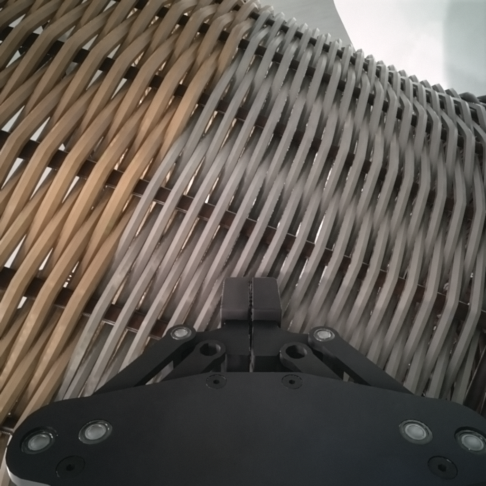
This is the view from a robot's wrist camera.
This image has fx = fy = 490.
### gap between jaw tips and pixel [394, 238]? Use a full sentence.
From the end effector fingertips to pixel [394, 238] it is 5.7 cm.

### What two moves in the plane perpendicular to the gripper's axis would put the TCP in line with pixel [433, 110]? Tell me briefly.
Go 8.3 cm right and 4.1 cm up.

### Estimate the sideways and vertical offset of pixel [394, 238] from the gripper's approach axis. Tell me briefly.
Go 5.1 cm right and 1.0 cm up.

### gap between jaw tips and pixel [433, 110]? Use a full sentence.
From the end effector fingertips to pixel [433, 110] it is 13.0 cm.

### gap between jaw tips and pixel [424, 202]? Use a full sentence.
From the end effector fingertips to pixel [424, 202] it is 7.5 cm.

